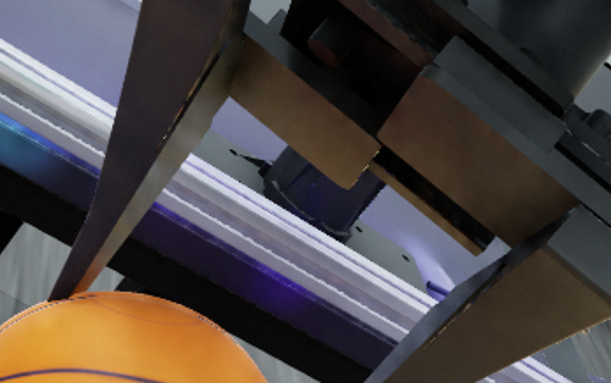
Question: I'd like the distance from the camera to the spot at [374, 255]. (Unit: centimetres) Return JSON.
Answer: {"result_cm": 87.8}

Question: I'd like the distance from the camera to the spot at [564, 50]. (Unit: centimetres) Return JSON.
Answer: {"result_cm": 31.0}

Question: I'd like the distance from the camera to the spot at [137, 95]. (Unit: centimetres) Return JSON.
Answer: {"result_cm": 31.0}

Question: I'd like the distance from the camera to the spot at [50, 208]. (Unit: centimetres) Return JSON.
Answer: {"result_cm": 74.3}

Question: I'd like the distance from the camera to the spot at [113, 25]. (Unit: centimetres) Return JSON.
Answer: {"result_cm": 91.7}

Question: I'd like the distance from the camera to the spot at [359, 111]. (Unit: centimetres) Return JSON.
Answer: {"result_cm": 32.4}

Question: how far is it the spot at [374, 255] to the spot at [387, 252]
(Unit: centimetres) Return JSON.
Answer: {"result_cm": 2.3}

